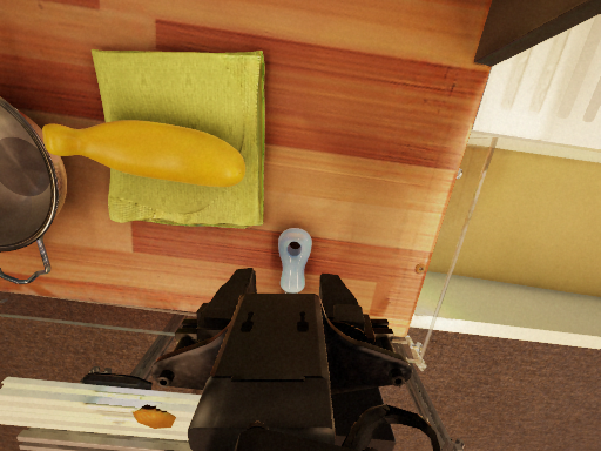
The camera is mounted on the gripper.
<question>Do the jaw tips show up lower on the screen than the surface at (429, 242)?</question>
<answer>Yes.</answer>
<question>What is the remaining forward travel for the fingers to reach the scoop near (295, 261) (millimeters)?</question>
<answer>Moving straight along its axis, the tool tip reaches the level of the scoop near (295, 261) after 13 millimeters.</answer>
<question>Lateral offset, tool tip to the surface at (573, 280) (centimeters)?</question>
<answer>The side offset from the fingertips to the surface at (573, 280) works out to 32.5 centimeters right.</answer>
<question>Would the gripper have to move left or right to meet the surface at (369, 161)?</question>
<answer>Relative to the gripper, the surface at (369, 161) is on the right.</answer>
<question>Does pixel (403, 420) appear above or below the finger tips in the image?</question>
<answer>In the image, pixel (403, 420) is below the finger tips.</answer>
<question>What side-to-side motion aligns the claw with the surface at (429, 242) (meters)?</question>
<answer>To line the gripper up with the surface at (429, 242), it needs to move 0.100 meters right.</answer>
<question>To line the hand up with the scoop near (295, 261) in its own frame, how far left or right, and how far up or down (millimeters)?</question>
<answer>The sideways and vertical offset from the gripper's axis to the scoop near (295, 261) is 4 millimeters right and 12 millimeters up.</answer>
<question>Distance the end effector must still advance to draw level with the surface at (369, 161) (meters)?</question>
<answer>The fingertips would draw level with the surface at (369, 161) after a forward move of 0.033 meters.</answer>
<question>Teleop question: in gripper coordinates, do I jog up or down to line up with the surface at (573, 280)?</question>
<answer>For pointing at the surface at (573, 280), the required vertical shift in the gripper's own frame is down.</answer>
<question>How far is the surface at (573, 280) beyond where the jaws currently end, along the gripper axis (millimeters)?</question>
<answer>The forward distance from the fingertips along the tool axis to the surface at (573, 280) is 127 millimeters.</answer>
